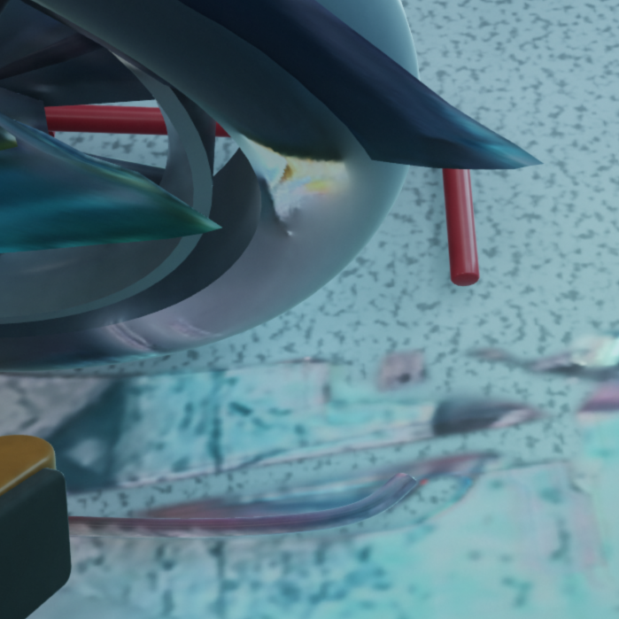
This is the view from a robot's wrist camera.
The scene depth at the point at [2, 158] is 43.2cm.
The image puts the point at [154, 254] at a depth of 67.5cm.
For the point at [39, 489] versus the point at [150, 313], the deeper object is the point at [150, 313].
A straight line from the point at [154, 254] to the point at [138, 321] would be 9.0cm long.
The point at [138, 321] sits 74.6cm from the camera.
